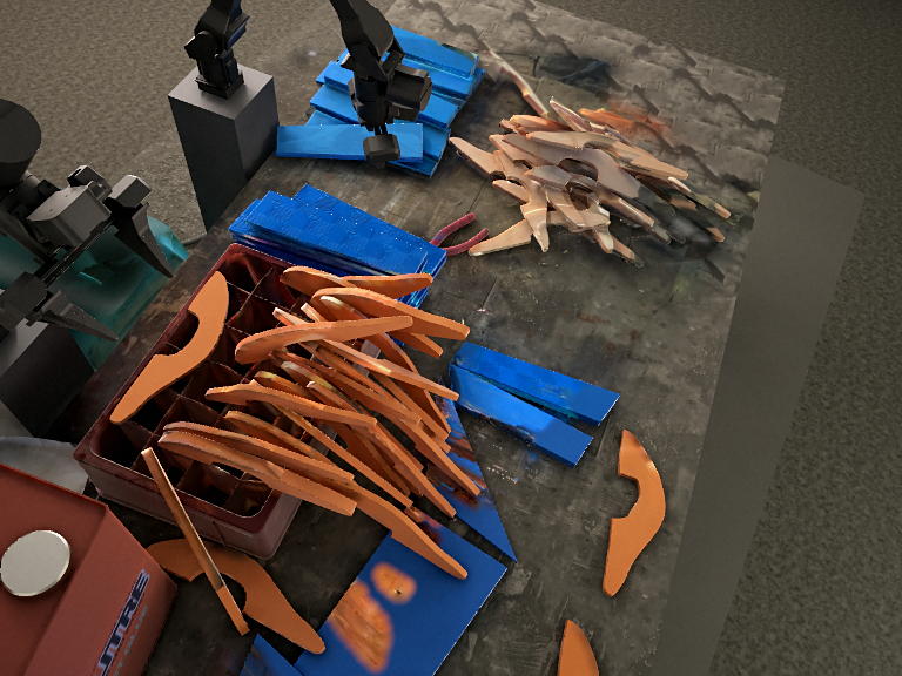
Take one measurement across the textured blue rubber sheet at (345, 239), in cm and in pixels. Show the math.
True size ≈ 29.7 cm
Edge pixels: (253, 209), (424, 266)
Apparent size = √((424 - 253)² + (266 - 209)²) = 180 px
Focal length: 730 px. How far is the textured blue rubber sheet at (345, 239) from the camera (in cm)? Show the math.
Distance = focal length × true size / apparent size = 730 × 29.7 / 180 = 120.5 cm
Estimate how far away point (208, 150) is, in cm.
143.3
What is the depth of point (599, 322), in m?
1.316
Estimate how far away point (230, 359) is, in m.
1.170
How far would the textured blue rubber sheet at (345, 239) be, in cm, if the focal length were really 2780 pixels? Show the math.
Distance = focal length × true size / apparent size = 2780 × 29.7 / 180 = 458.7 cm
